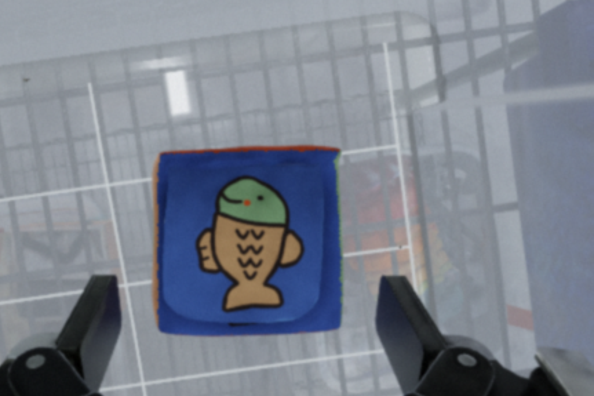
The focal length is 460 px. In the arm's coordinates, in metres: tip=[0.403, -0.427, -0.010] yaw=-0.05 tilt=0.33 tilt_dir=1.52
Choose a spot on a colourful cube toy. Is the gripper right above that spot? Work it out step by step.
Colourful cube toy: at (214, 278)
Going straight down, the gripper lands at: (247, 269)
Offset right in the picture ≈ -0.013 m
Offset up in the picture ≈ -0.004 m
Picture right, in the arm's axes = (cos(yaw), sin(yaw)) = (cos(-0.05), sin(-0.05)) = (0.999, -0.050)
Picture up, in the arm's axes = (-sin(yaw), cos(yaw)) = (0.050, 0.999)
Move = offset right * picture right + offset up * picture up = -0.013 * (0.999, -0.050) + (-0.004) * (0.050, 0.999) = (-0.013, -0.003) m
Goal = tip + move = (0.403, -0.427) + (-0.013, -0.003) = (0.390, -0.430) m
Distance to move = sqrt((-0.013)^2 + (-0.003)^2) = 0.013 m
Lined up (within 0.02 m)? 0.013 < 0.02, so yes
